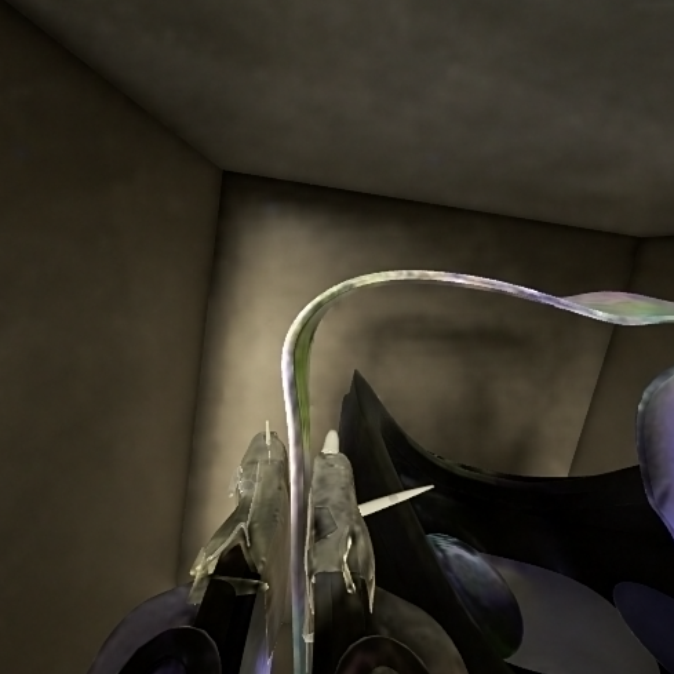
Operator: distance from camera to pixel (432, 343)?
(A) 6.1 inches
(B) 10.7 inches
Robot: B
Operator: Pixel (512, 375) is how far from the camera?
(A) 11.1 inches
(B) 5.2 inches
(C) 23.3 inches
Robot: A
Operator: Could you check which is nearer to the camera, pixel (153, 261) or pixel (673, 119)?
(A) pixel (673, 119)
(B) pixel (153, 261)
Robot: A
Operator: Estimate depth: pixel (310, 261).
(A) 75.6 inches
(B) 38.3 inches
(C) 9.8 inches
(D) 19.4 inches
Robot: C
Operator: Between pixel (203, 454) and pixel (524, 523), how far is it?
(A) 4.6 inches
(B) 10.0 inches
Robot: B
Operator: Estimate how far from the lens pixel (524, 523) is.
(A) 6.7 inches
(B) 27.1 inches
(C) 3.3 inches
(D) 13.5 inches
Robot: A
